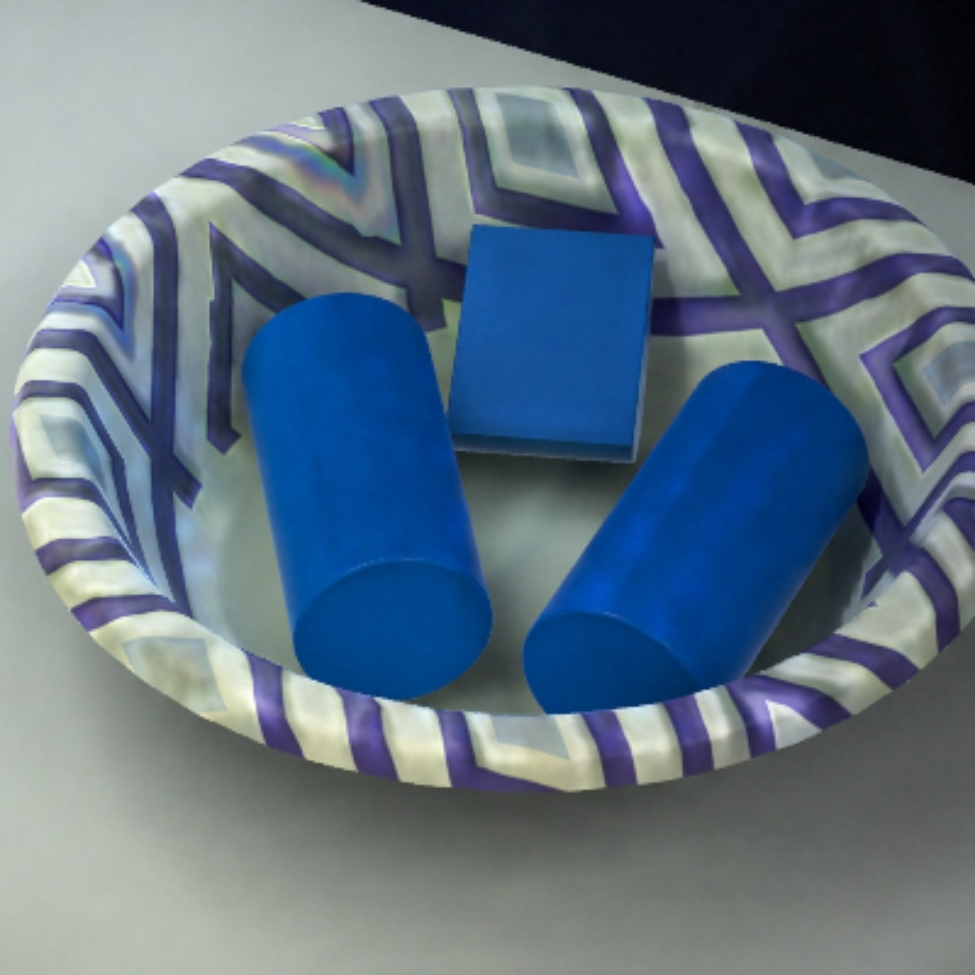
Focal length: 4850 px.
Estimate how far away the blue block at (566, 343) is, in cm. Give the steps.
Actual span ≈ 2.9 cm
Opposite edges: (458, 336), (648, 350)
Span in pixels = √((648 - 458)² + (350 - 336)²) = 191 px
Distance = focal length × actual span / span in pixels = 4850 × 2.9 / 191 = 73.6 cm
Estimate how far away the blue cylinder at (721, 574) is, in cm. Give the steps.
Actual span ≈ 2.9 cm
Opposite edges: (617, 503), (782, 616)
Span in pixels = √((782 - 617)² + (616 - 503)²) = 200 px
Distance = focal length × actual span / span in pixels = 4850 × 2.9 / 200 = 70.3 cm
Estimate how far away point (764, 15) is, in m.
2.057
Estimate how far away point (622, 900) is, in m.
0.691
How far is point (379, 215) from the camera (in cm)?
76.2
